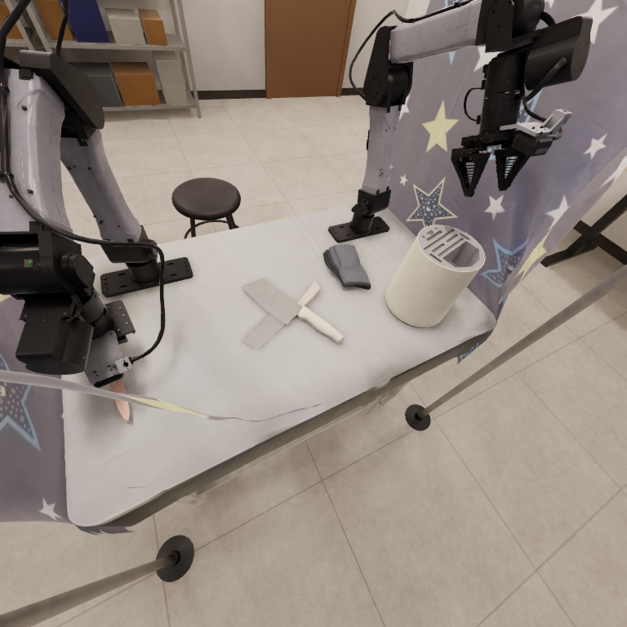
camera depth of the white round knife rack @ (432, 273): 58.5 centimetres.
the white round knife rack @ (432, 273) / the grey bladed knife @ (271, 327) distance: 36.8 centimetres.
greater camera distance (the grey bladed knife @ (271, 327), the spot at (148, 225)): The spot at (148, 225).
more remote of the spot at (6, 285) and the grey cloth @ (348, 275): The grey cloth @ (348, 275).
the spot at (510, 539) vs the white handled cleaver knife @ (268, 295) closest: The white handled cleaver knife @ (268, 295).
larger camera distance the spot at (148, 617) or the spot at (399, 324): The spot at (148, 617).
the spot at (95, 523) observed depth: 42.9 centimetres.
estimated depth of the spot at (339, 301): 73.9 centimetres.
